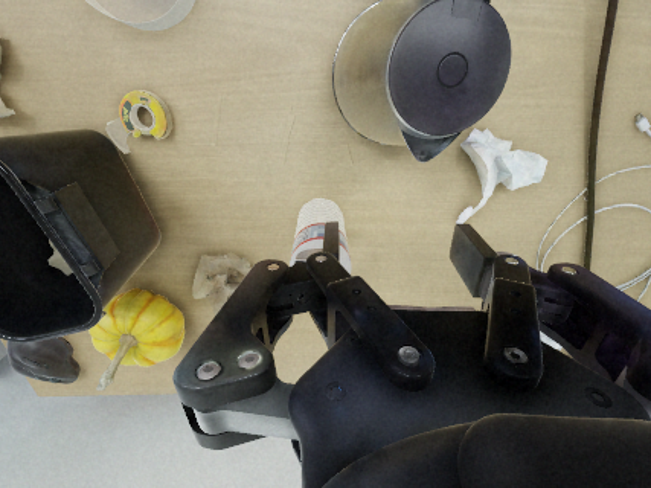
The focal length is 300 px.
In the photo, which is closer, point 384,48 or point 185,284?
point 384,48

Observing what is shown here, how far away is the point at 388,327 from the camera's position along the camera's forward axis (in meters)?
0.081

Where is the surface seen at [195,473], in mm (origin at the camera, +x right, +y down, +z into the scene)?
(-239, 424, 570)

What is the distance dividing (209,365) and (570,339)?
0.408 feet

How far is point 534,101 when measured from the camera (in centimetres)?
37.0

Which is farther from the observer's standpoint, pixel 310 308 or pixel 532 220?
pixel 532 220

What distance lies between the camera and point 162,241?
0.453m

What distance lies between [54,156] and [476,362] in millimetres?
380

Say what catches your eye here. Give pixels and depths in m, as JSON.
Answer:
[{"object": "yellow pumpkin", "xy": [130, 334], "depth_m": 0.453}, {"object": "small yellow tape roll", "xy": [153, 101], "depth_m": 0.353}, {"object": "crumpled tissues", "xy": [526, 165], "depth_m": 0.364}, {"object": "black cord", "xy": [599, 75], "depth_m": 0.342}, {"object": "black bin", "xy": [2, 290], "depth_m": 0.329}]

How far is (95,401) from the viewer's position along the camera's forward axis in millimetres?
702

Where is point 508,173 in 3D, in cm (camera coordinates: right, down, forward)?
(23.0, -8.9, 37.6)

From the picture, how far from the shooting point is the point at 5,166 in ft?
0.792

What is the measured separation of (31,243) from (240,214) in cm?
23.7

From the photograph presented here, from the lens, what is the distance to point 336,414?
6.7cm

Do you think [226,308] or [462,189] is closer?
[226,308]

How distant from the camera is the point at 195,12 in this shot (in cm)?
32.9

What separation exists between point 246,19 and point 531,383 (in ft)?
1.322

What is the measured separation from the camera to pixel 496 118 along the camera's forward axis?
378 mm
